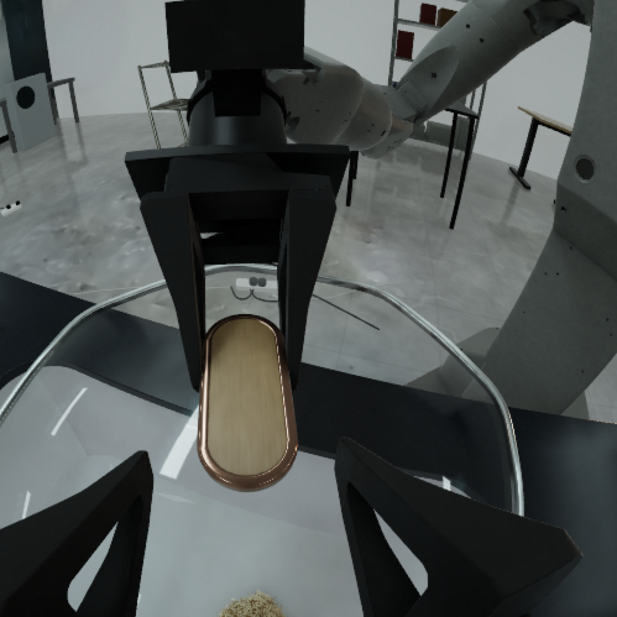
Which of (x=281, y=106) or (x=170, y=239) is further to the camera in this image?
(x=281, y=106)

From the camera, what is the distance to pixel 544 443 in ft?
0.844

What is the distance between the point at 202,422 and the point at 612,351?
533 millimetres

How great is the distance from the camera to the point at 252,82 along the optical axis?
121 millimetres

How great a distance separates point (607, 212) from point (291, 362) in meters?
0.407

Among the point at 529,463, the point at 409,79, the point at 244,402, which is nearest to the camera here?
the point at 244,402

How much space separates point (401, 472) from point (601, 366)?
0.515 meters

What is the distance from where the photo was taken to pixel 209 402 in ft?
0.392

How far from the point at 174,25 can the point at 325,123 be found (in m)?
0.236

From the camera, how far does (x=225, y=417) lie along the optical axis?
0.380 feet

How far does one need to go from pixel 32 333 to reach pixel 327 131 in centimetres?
35.5

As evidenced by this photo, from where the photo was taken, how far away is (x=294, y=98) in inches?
8.73

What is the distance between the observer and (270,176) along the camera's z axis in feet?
0.467

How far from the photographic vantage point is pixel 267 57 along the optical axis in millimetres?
89

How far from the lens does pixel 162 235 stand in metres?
0.123

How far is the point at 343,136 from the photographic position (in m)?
0.367

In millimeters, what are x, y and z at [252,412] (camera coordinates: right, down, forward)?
(-19, 36, 119)

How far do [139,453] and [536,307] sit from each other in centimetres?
56.7

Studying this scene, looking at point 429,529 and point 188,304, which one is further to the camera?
point 188,304

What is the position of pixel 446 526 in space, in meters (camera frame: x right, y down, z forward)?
(0.026, 0.037, 0.051)

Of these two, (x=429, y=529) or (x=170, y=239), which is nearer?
(x=429, y=529)

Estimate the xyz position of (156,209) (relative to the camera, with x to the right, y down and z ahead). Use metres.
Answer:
(-0.057, -0.038, 0.123)

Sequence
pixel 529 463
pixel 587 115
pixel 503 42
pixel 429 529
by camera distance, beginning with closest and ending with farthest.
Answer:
1. pixel 429 529
2. pixel 529 463
3. pixel 587 115
4. pixel 503 42
